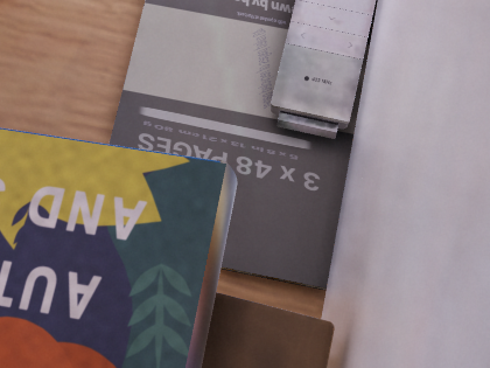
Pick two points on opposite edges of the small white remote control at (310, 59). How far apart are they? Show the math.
Physical size ≈ 4.3 cm
Endpoints: (282, 53), (360, 71)
Apparent size = sqrt((360 - 282)^2 + (71 - 53)^2) = 80 px
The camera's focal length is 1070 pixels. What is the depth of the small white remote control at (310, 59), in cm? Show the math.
Depth = focal length * physical size / apparent size = 1070 * 4.3 / 80 = 57.5 cm
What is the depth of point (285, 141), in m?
0.58
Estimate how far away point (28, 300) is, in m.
0.34
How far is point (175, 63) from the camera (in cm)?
59.7
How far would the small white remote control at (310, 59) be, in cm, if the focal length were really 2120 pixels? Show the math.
Depth = focal length * physical size / apparent size = 2120 * 4.3 / 80 = 114.0 cm
